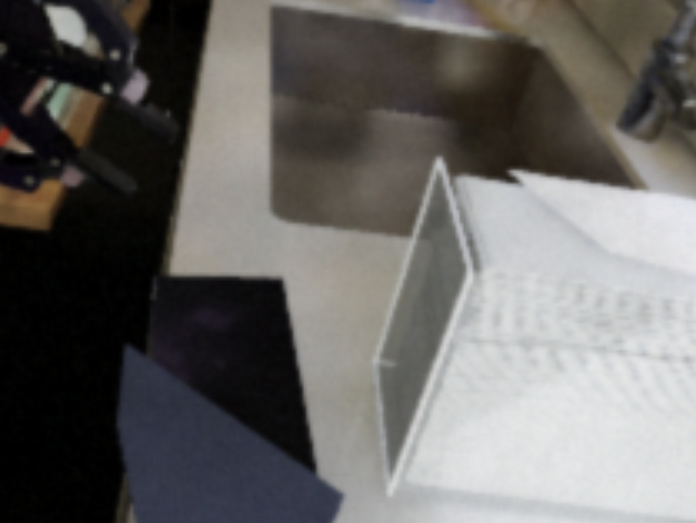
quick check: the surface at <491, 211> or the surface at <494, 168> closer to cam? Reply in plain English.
I'd say the surface at <491, 211>.
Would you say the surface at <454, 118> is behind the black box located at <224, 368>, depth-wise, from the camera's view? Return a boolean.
True
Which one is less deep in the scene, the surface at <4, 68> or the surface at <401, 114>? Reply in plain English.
Going with the surface at <4, 68>.
